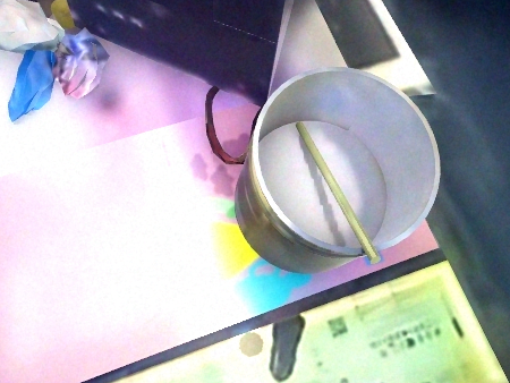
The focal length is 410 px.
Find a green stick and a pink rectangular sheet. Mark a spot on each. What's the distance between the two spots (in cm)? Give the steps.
Green stick: pixel (306, 138), depth ≈ 32.8 cm
Pink rectangular sheet: pixel (122, 252), depth ≈ 33.6 cm
Offset in the image plane ≈ 17.4 cm
Depth offset = 33.6 − 32.8 = 0.8 cm
Distance = √(offset in the image plane² + depth offset²) = √(17.4² + 0.8²) = 17.4 cm
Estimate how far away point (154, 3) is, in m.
0.324
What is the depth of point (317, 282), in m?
0.340
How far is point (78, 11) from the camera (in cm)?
37.0
